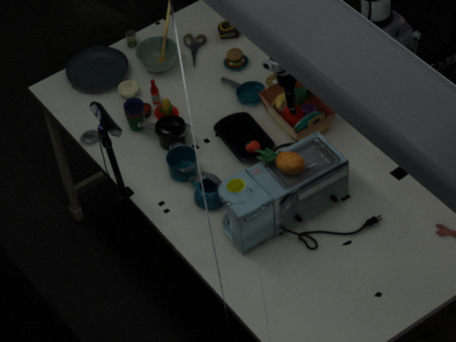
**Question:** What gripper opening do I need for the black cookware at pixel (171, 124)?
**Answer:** approximately 0.11 m

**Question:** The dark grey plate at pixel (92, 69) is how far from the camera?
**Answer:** approximately 4.82 m

